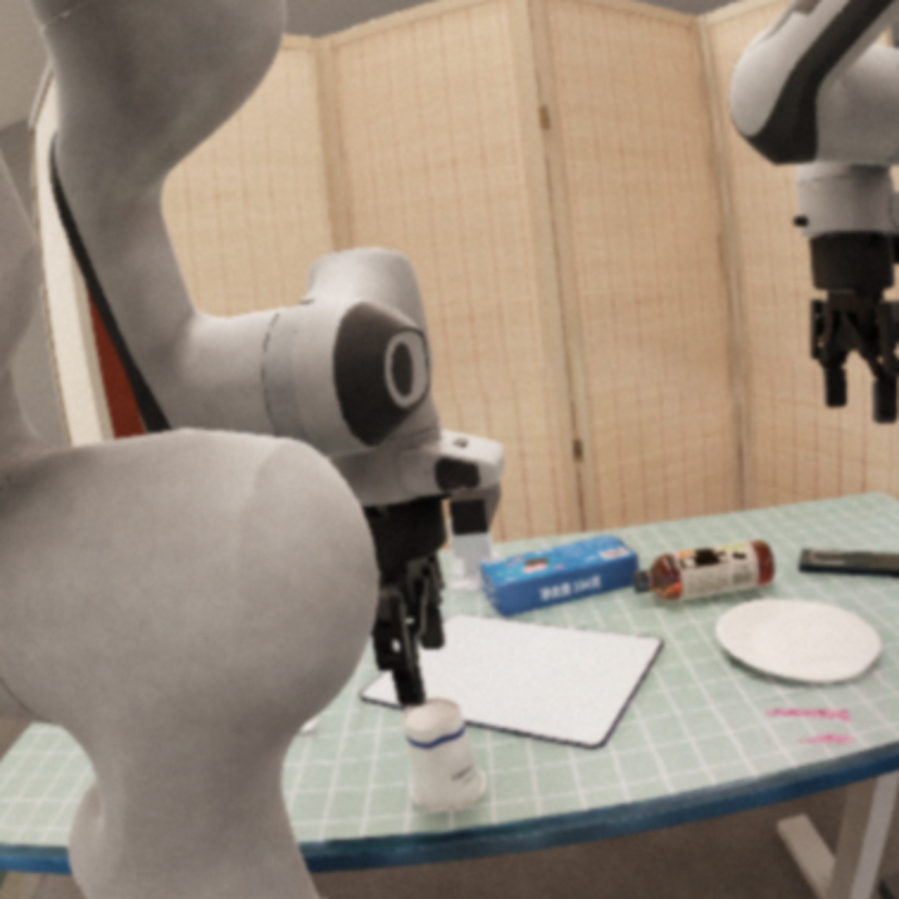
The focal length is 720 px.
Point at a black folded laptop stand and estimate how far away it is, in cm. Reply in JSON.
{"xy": [824, 557], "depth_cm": 99.4}
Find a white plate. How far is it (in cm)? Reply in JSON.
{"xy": [755, 638], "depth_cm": 82.8}
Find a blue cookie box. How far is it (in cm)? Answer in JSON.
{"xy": [514, 581], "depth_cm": 94.0}
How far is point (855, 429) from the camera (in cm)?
131.3
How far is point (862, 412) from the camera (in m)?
1.287
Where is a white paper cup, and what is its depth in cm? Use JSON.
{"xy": [436, 738], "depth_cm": 59.0}
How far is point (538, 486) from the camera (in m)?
1.401
